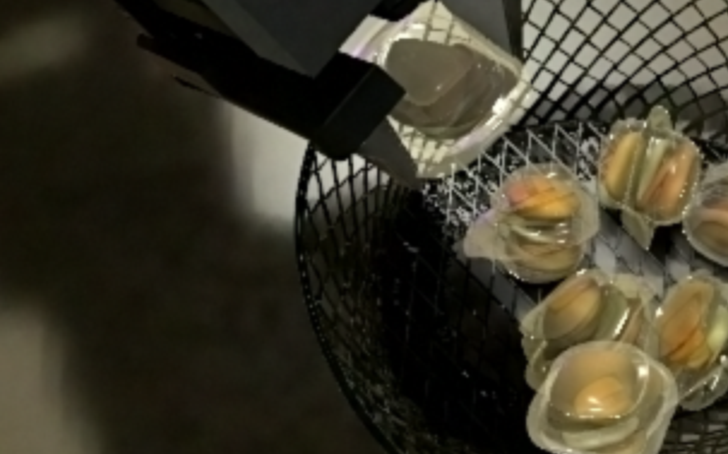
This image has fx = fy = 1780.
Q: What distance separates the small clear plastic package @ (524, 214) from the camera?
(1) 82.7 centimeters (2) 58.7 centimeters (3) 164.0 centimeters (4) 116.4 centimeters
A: 2
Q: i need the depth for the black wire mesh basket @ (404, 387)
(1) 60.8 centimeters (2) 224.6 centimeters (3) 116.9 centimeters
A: 1
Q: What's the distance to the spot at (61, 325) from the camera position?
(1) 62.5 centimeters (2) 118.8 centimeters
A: 1
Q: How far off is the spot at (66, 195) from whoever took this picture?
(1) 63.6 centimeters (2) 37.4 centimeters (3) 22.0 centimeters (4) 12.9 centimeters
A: 1
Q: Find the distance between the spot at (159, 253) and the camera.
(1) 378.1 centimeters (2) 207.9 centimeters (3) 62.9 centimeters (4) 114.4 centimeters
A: 3
